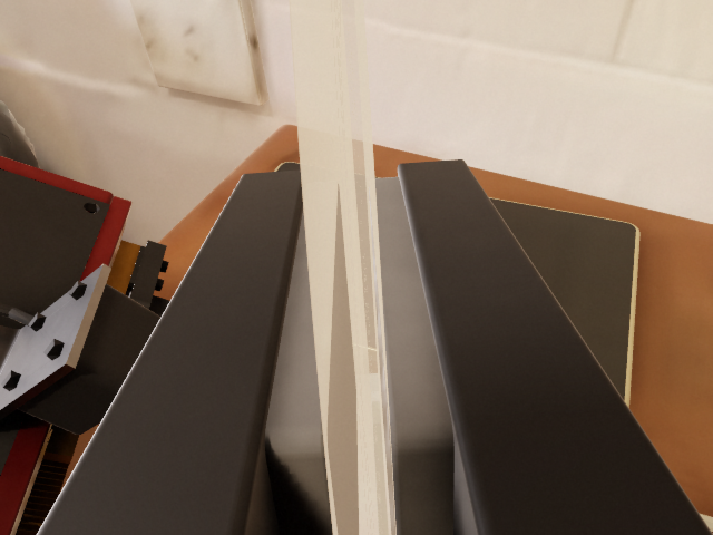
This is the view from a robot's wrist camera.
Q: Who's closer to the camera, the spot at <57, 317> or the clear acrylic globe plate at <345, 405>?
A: clear acrylic globe plate at <345, 405>
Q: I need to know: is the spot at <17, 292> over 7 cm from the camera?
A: Yes
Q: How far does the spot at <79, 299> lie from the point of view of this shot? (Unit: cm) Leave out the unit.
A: 13.1
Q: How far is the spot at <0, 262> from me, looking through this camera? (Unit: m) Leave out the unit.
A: 0.161
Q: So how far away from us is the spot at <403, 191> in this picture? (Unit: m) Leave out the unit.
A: 0.055
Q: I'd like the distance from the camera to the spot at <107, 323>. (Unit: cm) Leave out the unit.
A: 12.9
